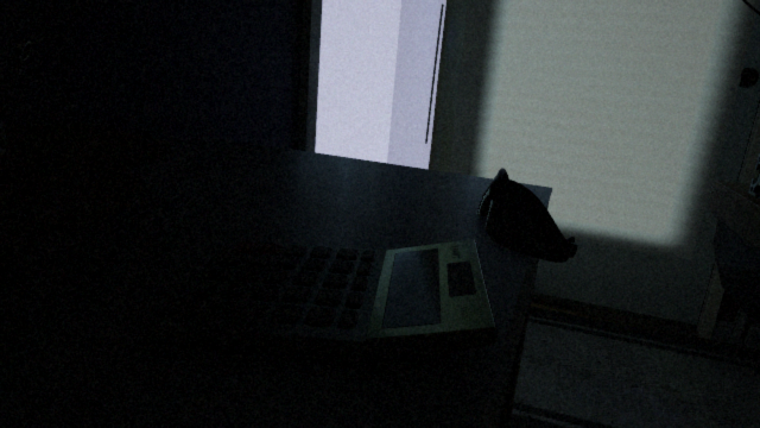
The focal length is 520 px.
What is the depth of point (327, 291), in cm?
23.2
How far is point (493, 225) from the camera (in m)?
0.367
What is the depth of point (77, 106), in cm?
53.7
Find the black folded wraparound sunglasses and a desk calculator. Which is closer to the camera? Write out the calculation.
Black folded wraparound sunglasses: pixel (511, 208), depth ≈ 35.5 cm
Desk calculator: pixel (365, 312), depth ≈ 21.9 cm
Comparison: 21.9 < 35.5
Closer: desk calculator
